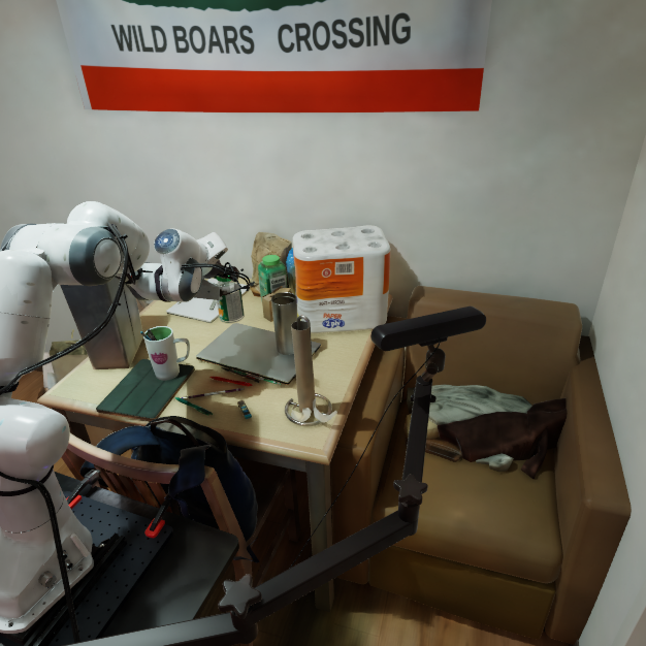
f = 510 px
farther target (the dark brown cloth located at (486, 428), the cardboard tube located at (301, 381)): the dark brown cloth
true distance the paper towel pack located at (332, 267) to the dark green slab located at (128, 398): 0.74 meters
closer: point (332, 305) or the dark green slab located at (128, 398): the dark green slab located at (128, 398)
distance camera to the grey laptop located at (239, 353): 1.68 meters
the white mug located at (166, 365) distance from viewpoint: 1.55 meters
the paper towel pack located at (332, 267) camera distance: 1.67 meters
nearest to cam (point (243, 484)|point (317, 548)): point (243, 484)
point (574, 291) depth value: 1.82 meters
